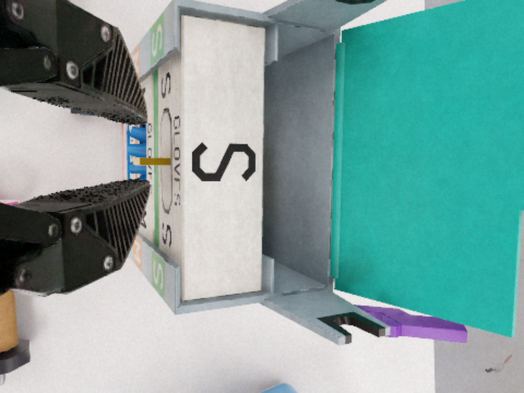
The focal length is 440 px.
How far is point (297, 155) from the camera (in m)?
0.280
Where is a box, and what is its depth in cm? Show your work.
Location: (233, 106)
Opposite edges: (205, 298), (209, 18)
Span in pixels = √((209 - 205)² + (298 - 18)²) = 280 px
Physical span ≈ 13.9 cm
Distance from the camera = focal length × physical span / span in pixels = 440 × 13.9 / 280 = 21.8 cm
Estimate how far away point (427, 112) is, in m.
0.205
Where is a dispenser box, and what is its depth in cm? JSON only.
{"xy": [426, 198], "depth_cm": 20.8}
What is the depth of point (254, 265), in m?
0.234
